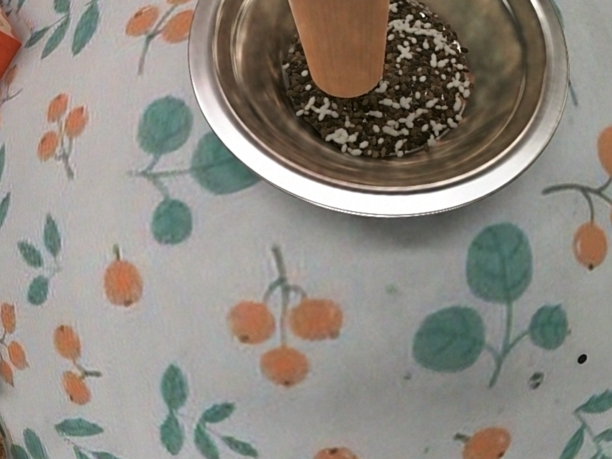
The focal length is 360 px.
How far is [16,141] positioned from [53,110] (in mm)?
42

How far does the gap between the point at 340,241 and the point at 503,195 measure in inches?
2.89

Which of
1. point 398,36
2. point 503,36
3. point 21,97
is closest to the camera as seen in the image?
point 503,36

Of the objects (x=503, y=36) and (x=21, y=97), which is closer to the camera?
(x=503, y=36)

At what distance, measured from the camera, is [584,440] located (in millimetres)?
124

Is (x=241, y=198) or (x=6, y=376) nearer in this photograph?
(x=241, y=198)

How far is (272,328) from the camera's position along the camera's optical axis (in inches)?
5.90

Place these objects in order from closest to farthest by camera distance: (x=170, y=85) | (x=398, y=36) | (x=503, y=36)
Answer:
(x=503, y=36), (x=398, y=36), (x=170, y=85)

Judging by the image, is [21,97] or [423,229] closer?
[423,229]

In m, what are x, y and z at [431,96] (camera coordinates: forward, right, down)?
(0.136, 0.053, -0.056)

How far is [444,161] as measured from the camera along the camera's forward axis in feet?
0.363

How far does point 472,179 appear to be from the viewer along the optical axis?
96 mm

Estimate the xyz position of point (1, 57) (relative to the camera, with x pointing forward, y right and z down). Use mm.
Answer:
(173, -224, -128)

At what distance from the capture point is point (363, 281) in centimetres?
14.4

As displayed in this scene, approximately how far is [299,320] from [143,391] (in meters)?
0.095

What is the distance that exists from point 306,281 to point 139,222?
0.282 ft

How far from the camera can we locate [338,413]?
0.475 feet

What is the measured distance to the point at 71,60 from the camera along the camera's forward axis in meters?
0.171

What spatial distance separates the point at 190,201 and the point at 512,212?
0.142m

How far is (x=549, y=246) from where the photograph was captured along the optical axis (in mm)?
132

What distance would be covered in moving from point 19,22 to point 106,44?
0.420 ft

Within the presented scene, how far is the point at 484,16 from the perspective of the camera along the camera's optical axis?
115mm

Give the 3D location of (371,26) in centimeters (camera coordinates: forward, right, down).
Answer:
(7.7, 1.6, -5.0)
